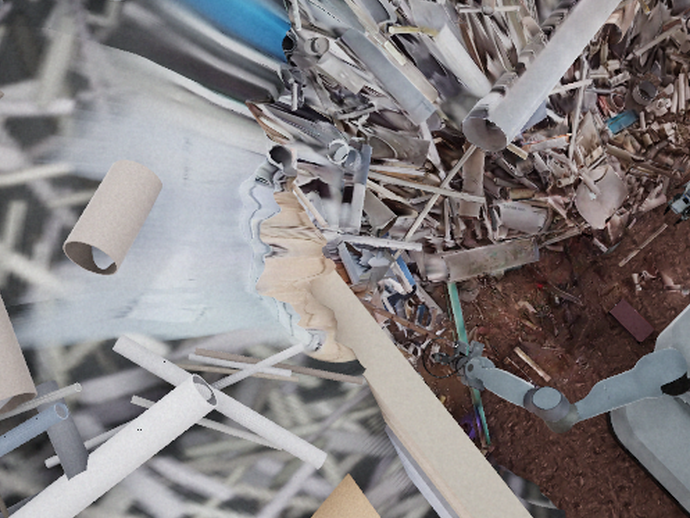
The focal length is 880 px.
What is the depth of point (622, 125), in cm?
356.2
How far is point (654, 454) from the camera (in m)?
2.898
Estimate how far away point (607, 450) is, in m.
3.139
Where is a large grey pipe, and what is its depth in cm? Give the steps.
Location: (517, 90)
Edges: (560, 2), (596, 31)
Apparent size = sqrt((596 - 560)^2 + (31 - 2)^2) = 46 px
Physical size ≈ 17.1 cm
Distance = focal length * physical size / apparent size = 880 * 17.1 / 46 = 327.1 cm
